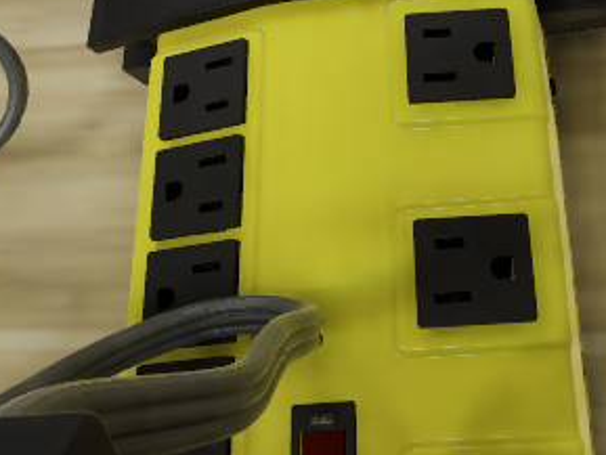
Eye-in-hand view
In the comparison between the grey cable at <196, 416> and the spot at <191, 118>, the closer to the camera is the grey cable at <196, 416>.
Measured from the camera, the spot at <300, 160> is twenty-one centimetres away.
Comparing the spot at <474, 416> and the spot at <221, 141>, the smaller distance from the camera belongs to the spot at <474, 416>.
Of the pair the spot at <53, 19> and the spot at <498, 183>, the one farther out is the spot at <53, 19>.
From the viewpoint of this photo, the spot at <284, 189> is twenty centimetres away.
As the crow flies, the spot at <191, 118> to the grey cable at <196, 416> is thirteen centimetres.
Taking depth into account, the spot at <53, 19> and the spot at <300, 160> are fifteen centimetres apart.
